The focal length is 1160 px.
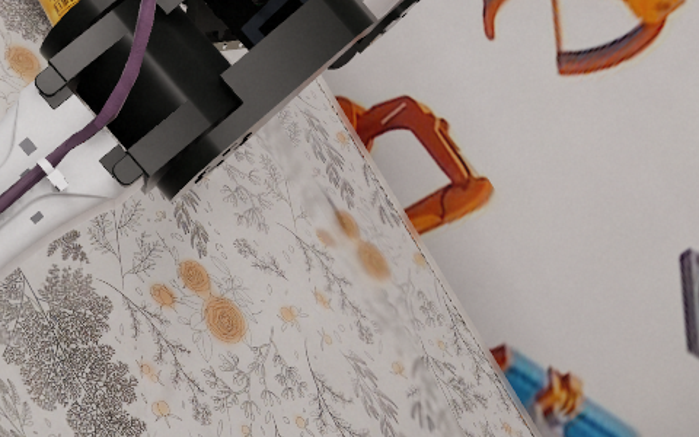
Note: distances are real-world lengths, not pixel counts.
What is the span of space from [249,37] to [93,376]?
0.351 m

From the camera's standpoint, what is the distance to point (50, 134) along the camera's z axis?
1.607 ft

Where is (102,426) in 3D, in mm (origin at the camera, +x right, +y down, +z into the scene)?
(-168, 141, 785)

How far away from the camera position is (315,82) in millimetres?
1162

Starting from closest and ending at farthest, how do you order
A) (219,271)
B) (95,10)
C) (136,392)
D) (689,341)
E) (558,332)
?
1. (95,10)
2. (136,392)
3. (219,271)
4. (689,341)
5. (558,332)

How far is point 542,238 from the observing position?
3.565 feet

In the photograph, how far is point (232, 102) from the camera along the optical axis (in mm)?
506

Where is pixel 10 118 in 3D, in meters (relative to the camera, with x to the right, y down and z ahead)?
(-0.145, -0.043, 0.490)

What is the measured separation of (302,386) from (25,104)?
1.599 feet

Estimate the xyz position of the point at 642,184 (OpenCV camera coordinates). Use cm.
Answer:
(25.6, -3.0, 101.9)

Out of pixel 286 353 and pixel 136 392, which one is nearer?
pixel 136 392

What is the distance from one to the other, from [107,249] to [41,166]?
395mm

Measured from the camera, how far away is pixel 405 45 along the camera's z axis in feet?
3.720

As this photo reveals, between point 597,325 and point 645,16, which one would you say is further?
point 597,325

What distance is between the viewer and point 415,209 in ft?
3.819

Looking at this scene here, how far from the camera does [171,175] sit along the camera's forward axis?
50.7 cm

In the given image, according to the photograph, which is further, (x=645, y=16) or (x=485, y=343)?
(x=485, y=343)

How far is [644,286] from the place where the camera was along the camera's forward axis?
1.036 metres

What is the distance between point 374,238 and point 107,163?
0.616 m

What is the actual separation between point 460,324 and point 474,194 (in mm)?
125

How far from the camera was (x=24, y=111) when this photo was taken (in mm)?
489

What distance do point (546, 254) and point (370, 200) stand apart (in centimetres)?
17.4

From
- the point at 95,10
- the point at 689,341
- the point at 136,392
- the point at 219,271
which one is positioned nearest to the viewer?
the point at 95,10
